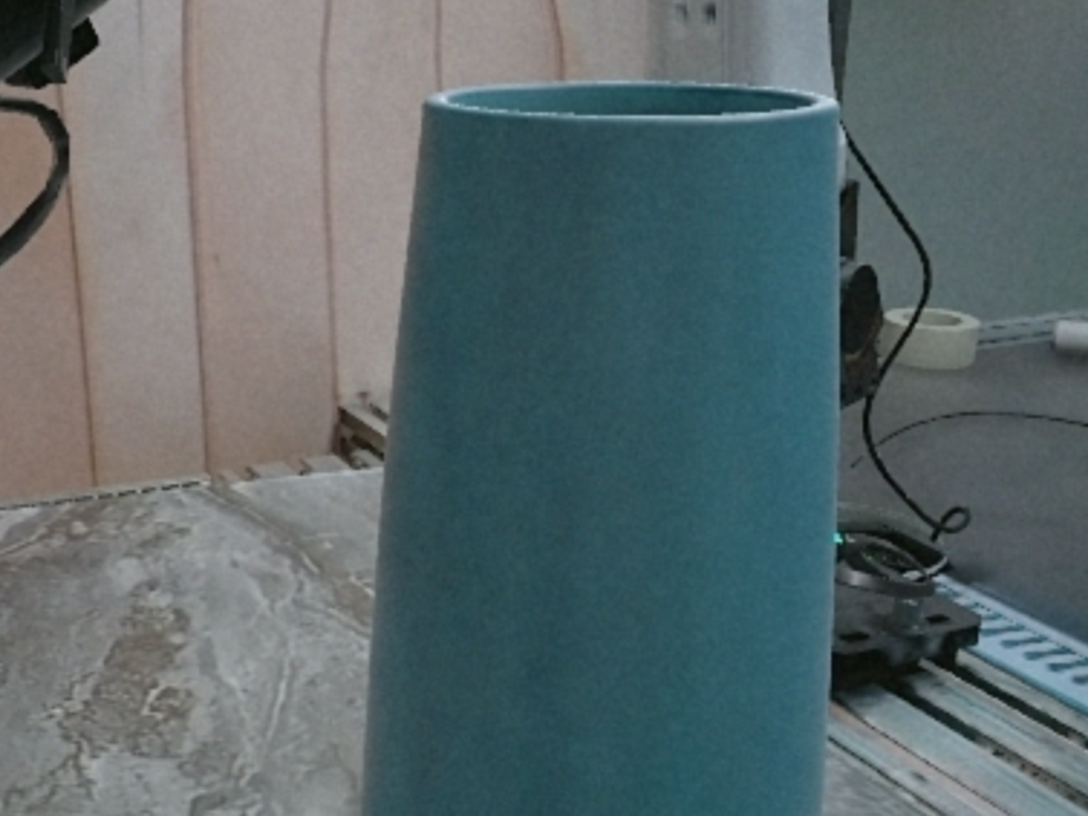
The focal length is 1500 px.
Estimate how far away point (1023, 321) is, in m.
1.024
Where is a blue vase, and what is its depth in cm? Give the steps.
Position in the image: (555, 713)
Edge pixels: (370, 662), (827, 686)
Apparent span = √((827 − 370)² + (686 − 662)²) = 458 px
True span ≈ 8.1 cm
Depth = focal length × true span / apparent span = 1500 × 8.1 / 458 = 26.5 cm
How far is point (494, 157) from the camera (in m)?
0.232
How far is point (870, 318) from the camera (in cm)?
53.0
